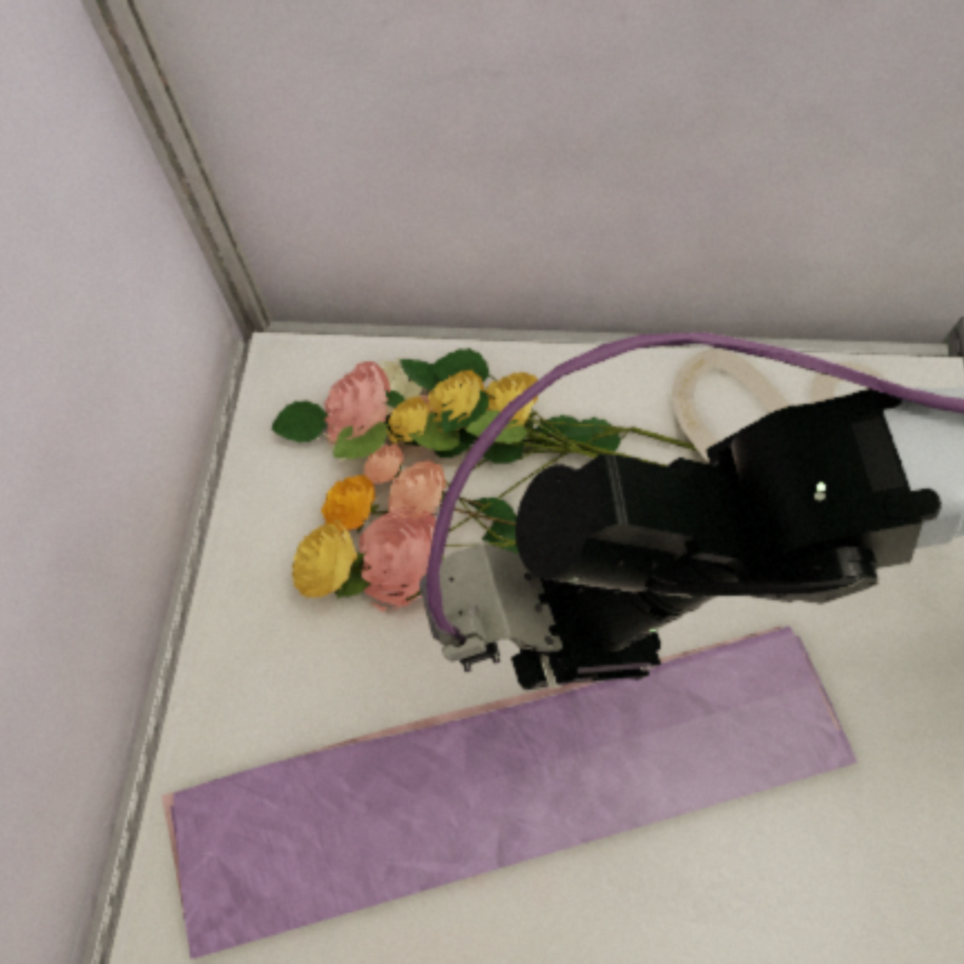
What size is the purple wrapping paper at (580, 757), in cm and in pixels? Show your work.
Real size ≈ 55.0 cm
Edge pixels: (176, 876), (823, 686)
Size in the image = √((823 - 176)² + (876 - 686)²) = 674 px
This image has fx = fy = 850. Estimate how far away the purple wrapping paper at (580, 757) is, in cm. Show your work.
Distance from the camera = focal length × real size / size in the image = 850 × 55.0 / 674 = 69.4 cm
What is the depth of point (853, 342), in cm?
87.6
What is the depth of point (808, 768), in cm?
67.7
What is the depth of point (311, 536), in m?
0.762
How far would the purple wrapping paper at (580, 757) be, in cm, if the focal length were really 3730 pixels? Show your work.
Distance from the camera = focal length × real size / size in the image = 3730 × 55.0 / 674 = 304.4 cm
